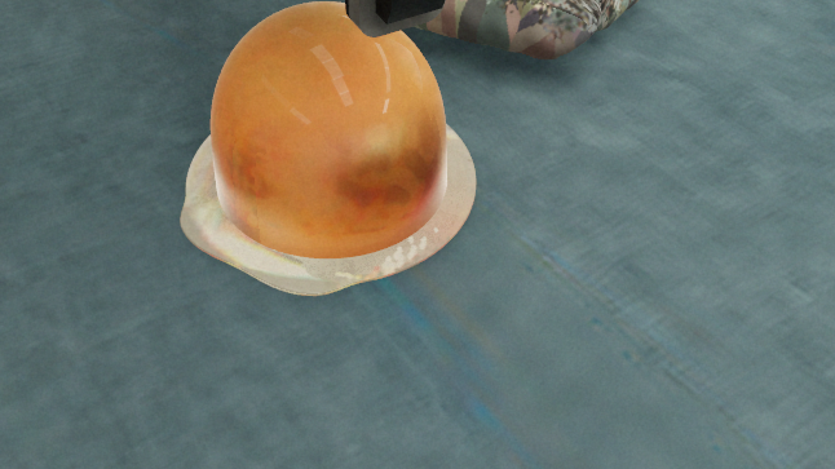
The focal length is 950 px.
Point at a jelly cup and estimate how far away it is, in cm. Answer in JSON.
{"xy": [336, 146], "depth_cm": 25.6}
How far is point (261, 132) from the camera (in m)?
0.256
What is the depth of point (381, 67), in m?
0.260
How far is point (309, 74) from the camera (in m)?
0.253
